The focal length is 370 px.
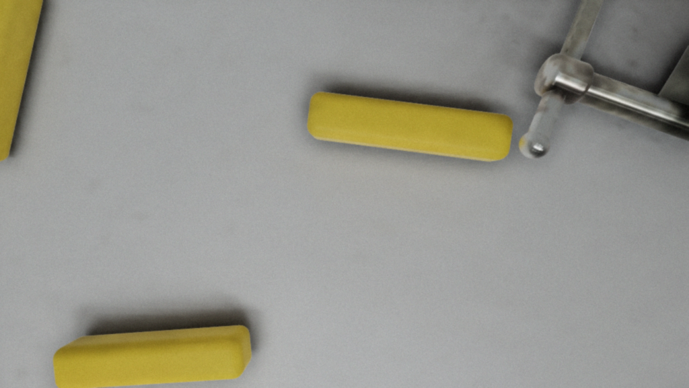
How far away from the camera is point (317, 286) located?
0.109 meters

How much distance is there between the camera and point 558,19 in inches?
4.08

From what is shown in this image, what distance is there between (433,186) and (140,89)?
0.297 feet

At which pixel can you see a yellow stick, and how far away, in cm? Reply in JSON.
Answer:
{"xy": [480, 126], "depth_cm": 9.3}

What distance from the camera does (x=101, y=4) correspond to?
10.9cm

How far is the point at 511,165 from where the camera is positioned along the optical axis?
0.105 metres

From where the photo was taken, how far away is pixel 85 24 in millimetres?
110

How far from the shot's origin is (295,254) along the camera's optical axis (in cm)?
10.9

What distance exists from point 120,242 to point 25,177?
3.5 cm

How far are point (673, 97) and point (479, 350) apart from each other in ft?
0.270

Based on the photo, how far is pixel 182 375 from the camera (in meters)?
0.099

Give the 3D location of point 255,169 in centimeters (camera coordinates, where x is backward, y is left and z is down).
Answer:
(-10.9, 2.6, -0.7)

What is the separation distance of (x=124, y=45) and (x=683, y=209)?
0.548 ft

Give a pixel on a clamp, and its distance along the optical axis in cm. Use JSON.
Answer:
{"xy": [669, 116], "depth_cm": 8.4}

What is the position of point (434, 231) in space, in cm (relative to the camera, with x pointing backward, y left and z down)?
(-10.7, -2.6, 1.1)

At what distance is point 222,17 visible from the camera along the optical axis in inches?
4.25
